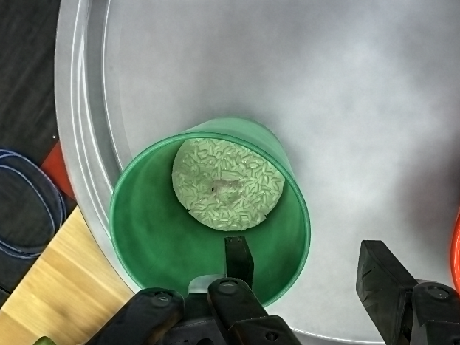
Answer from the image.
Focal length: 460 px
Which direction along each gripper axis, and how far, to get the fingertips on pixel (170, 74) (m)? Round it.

Left: 0.06 m, up: 0.06 m, forward: 0.09 m

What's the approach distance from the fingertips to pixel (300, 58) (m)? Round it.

0.08 m

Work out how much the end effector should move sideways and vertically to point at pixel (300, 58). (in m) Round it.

Right: 0.01 m, up: 0.07 m

